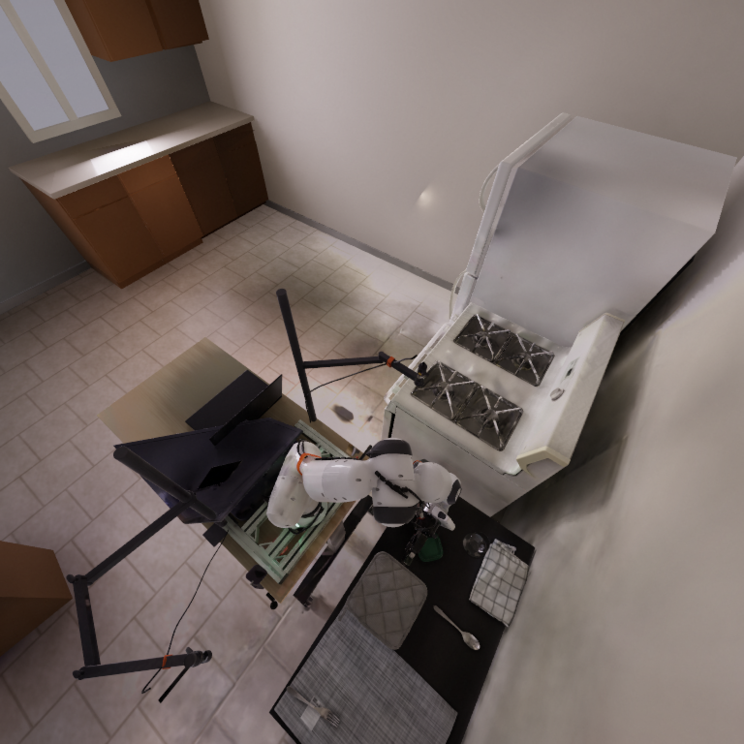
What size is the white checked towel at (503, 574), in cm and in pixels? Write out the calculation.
Physical span ≈ 24.7 cm
Edges: (488, 614), (514, 547)
Apparent span = √((514 - 488)² + (614 - 547)²) = 72 px
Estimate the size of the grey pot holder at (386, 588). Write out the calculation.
Physical span ≈ 21.4 cm
Edges: (356, 583), (417, 616)
Apparent span = √((417 - 356)² + (616 - 583)²) = 69 px
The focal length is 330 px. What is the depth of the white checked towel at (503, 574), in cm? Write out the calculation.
Depth = focal length · physical span / apparent span = 330 · 24.7 / 72 = 113.2 cm
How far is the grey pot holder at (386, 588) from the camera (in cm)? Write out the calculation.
Depth = focal length · physical span / apparent span = 330 · 21.4 / 69 = 102.3 cm
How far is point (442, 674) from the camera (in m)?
1.052
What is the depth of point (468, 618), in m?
1.136
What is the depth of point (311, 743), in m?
0.958
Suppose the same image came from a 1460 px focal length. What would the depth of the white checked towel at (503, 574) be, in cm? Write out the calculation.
Depth = focal length · physical span / apparent span = 1460 · 24.7 / 72 = 500.9 cm
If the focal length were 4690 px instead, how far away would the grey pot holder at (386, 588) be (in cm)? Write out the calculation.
Depth = focal length · physical span / apparent span = 4690 · 21.4 / 69 = 1454.6 cm
